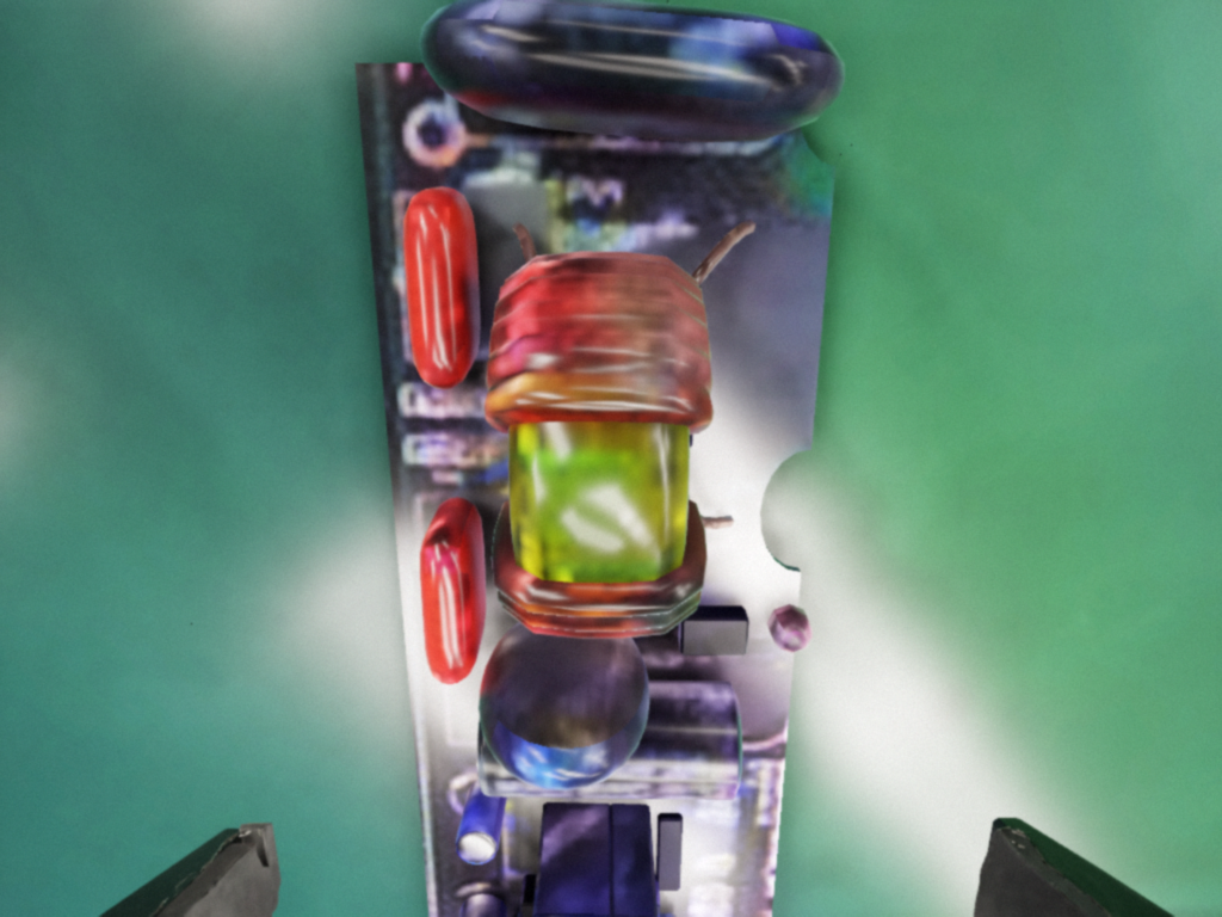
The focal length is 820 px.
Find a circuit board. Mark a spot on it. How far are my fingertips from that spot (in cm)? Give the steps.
Where the fingertips would meet: at (623, 868), depth ≈ 9.3 cm
Circuit board: at (559, 447), depth ≈ 7.5 cm
Forward = object depth − fingertip depth = 7.5 − 9.3 = -1.8 cm
Right of the fingertips ≈ -0.6 cm
Down from the fingertips ≈ -4.8 cm
Total distance = √(forward² + right² + down²) = √((-1.8)² + (-0.6)² + (-4.8)²) = 5.2 cm
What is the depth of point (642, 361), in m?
0.074
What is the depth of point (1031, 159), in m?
0.113
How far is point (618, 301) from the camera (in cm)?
7.7
